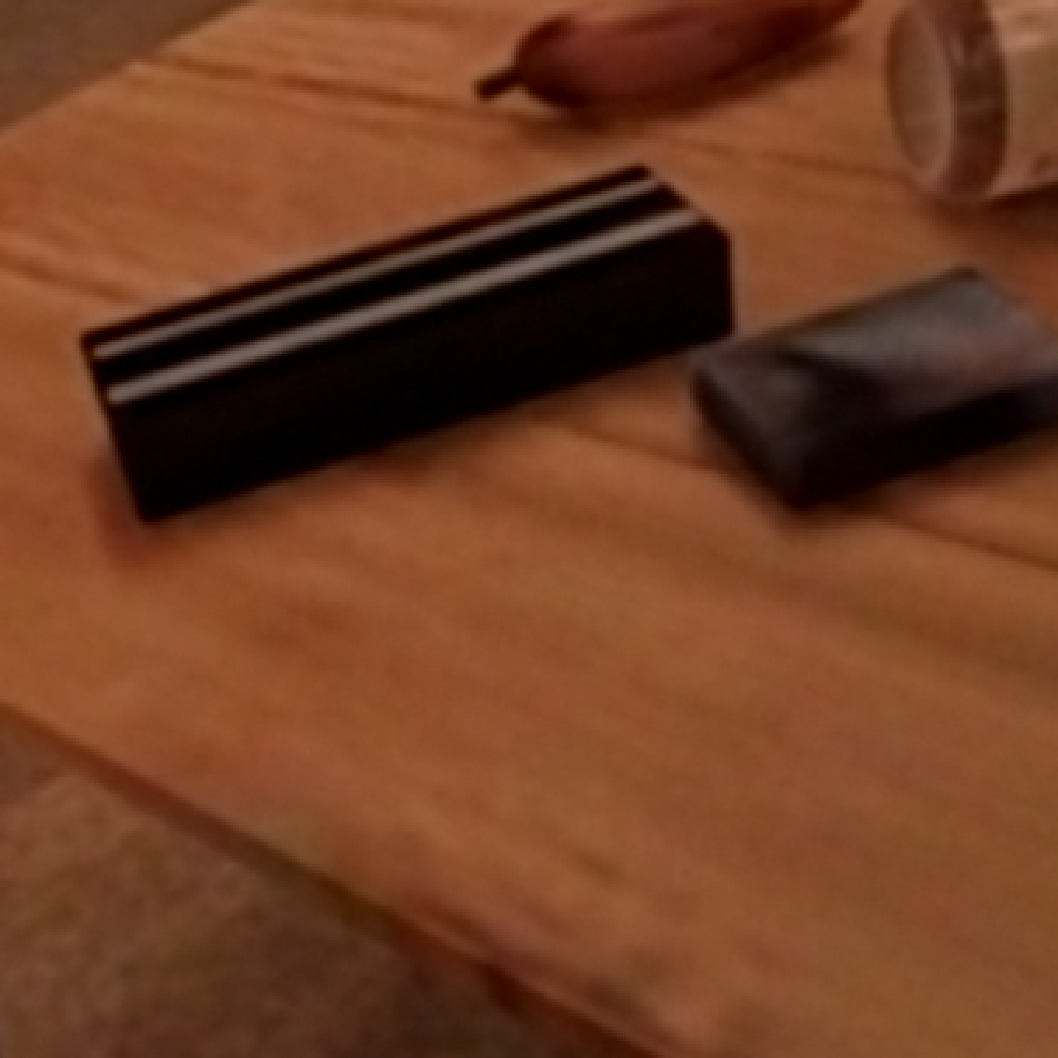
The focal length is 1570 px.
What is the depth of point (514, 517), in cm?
37.4
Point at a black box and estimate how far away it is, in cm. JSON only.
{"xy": [500, 282], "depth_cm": 40.3}
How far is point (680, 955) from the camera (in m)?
0.268
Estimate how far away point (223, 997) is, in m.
0.848
